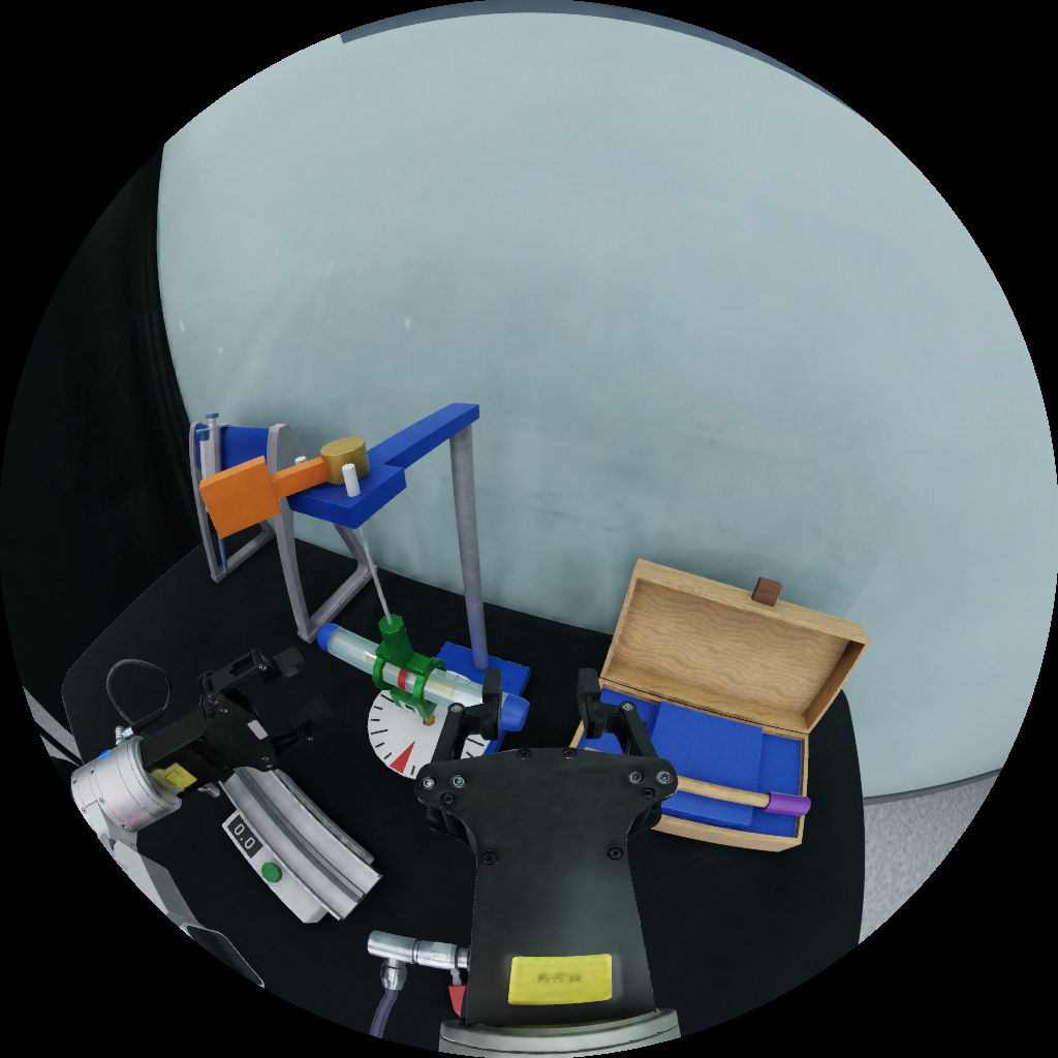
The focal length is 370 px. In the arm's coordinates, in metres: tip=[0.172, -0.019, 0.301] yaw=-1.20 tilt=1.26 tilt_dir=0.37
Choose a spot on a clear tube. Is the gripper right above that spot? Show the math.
Clear tube: at (332, 643)
Going straight down, the gripper lands at: (528, 792)
Offset right in the picture ≈ -0.154 m
Offset up in the picture ≈ 0.058 m
Picture right, in the arm's axes = (cos(yaw), sin(yaw)) = (cos(-1.20), sin(-1.20)) = (0.362, -0.932)
Picture up, in the arm's axes = (-sin(yaw), cos(yaw)) = (0.932, 0.362)
Move = offset right × picture right + offset up × picture up = -0.154 × (0.362, -0.932) + 0.058 × (0.932, 0.362) = (-0.002, 0.165) m
Goal = tip + move = (0.172, -0.019) + (-0.002, 0.165) = (0.170, 0.146) m
Distance to move = √((-0.002)² + 0.165²) = 0.165 m
Lined up (within 0.02 m)? 0.165 ≥ 0.02, so no
